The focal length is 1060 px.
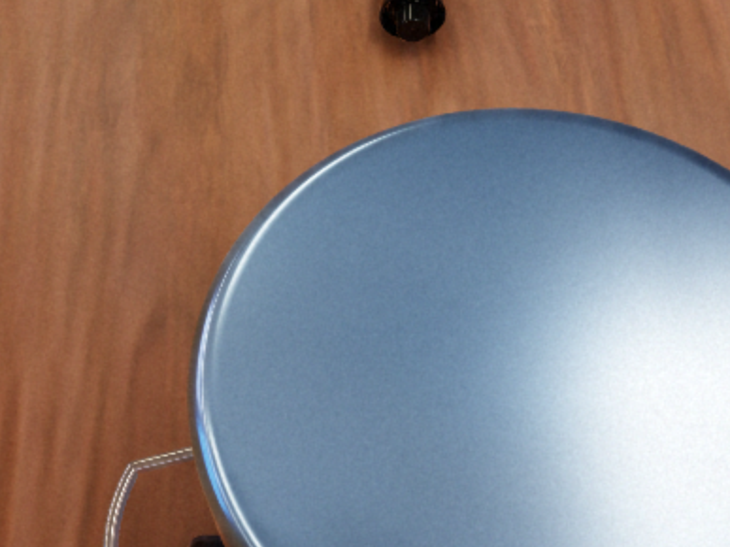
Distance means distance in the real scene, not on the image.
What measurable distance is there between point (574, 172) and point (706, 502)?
5.1 centimetres

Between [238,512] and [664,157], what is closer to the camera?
[238,512]

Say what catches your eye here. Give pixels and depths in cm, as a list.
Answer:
- silver metal container (625, 383): 13.6 cm

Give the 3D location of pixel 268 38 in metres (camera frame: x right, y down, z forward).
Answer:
(-0.028, -0.067, 0.304)

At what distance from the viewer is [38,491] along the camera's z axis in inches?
9.23

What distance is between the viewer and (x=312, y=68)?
0.979 ft

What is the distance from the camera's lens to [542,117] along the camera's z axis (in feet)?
0.530

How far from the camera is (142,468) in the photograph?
19.1 cm

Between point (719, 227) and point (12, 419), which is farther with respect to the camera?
point (12, 419)

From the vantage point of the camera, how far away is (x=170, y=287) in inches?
10.31

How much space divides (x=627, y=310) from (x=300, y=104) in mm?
166

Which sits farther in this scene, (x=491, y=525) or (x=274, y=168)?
(x=274, y=168)

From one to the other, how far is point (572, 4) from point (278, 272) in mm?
196

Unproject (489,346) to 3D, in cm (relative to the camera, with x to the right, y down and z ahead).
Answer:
(1.6, 1.0, 14.0)

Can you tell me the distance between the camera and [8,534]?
229mm

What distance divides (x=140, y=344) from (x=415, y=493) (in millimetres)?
139

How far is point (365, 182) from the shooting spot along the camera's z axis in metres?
0.155

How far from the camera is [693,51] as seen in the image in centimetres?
30.3
